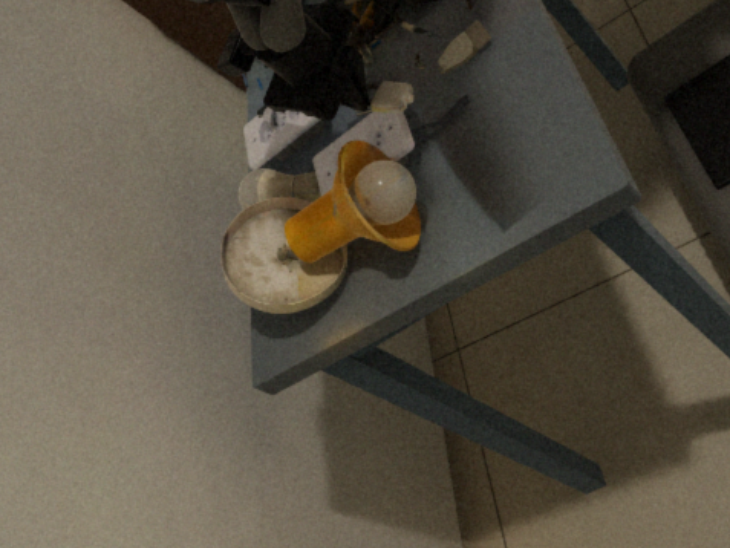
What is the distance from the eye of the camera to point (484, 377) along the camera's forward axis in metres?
1.64

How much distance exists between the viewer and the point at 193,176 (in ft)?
4.49

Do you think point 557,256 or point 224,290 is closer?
point 224,290

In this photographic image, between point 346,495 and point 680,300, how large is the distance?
1.978 feet

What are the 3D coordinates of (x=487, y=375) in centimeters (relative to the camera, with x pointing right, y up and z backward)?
(22.7, -18.9, -163.2)

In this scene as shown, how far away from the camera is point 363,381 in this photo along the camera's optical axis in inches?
40.00

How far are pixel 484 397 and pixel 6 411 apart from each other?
917 mm

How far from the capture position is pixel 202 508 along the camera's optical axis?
1087 millimetres

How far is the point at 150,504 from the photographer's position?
102.6 centimetres

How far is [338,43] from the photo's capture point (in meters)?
0.79

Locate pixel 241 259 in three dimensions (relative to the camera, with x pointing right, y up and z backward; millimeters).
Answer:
(-129, 15, -914)

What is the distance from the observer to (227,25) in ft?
6.77

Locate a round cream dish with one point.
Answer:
(308, 262)

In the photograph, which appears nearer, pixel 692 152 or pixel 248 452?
pixel 248 452

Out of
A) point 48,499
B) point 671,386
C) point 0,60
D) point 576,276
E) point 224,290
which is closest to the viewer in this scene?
point 48,499

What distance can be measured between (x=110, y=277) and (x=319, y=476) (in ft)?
1.39

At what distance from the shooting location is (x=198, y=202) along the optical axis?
1.35 metres

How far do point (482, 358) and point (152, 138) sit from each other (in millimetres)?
730
